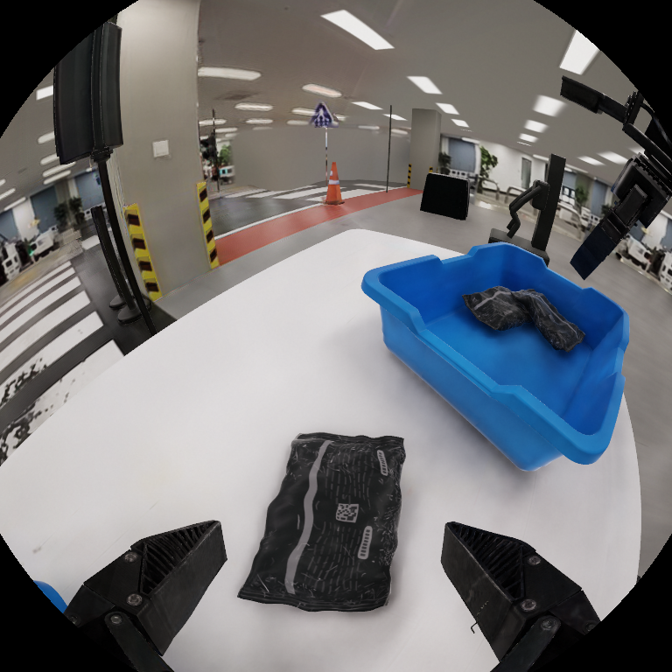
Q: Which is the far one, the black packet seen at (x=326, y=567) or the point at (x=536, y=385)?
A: The point at (x=536, y=385)
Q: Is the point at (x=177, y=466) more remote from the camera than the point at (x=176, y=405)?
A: No
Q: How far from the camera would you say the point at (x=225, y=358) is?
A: 26.2cm
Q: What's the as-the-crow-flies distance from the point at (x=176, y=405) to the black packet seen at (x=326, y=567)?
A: 18.6cm
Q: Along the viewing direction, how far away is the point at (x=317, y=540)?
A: 11.8cm
